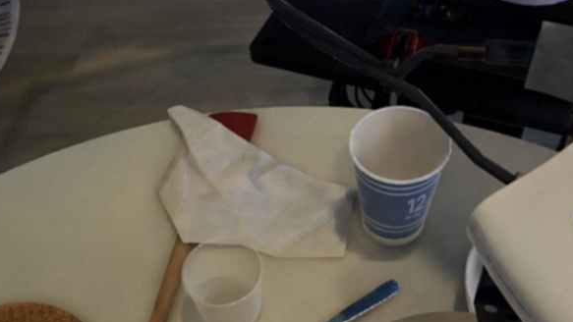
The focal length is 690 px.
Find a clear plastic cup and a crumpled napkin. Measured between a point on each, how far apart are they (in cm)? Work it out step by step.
Clear plastic cup: at (226, 295), depth: about 64.5 cm
Crumpled napkin: at (310, 216), depth: about 68.7 cm
Offset in the image plane: about 10.6 cm
Depth offset = 68.7 - 64.5 = 4.2 cm
Straight-line distance = sqrt(offset in the image plane^2 + depth offset^2) = sqrt(10.6^2 + 4.2^2) = 11.4 cm
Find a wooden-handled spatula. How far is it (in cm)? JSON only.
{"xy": [159, 320], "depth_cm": 62.6}
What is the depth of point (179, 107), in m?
0.786
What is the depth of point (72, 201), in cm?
73.5
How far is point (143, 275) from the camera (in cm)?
66.8
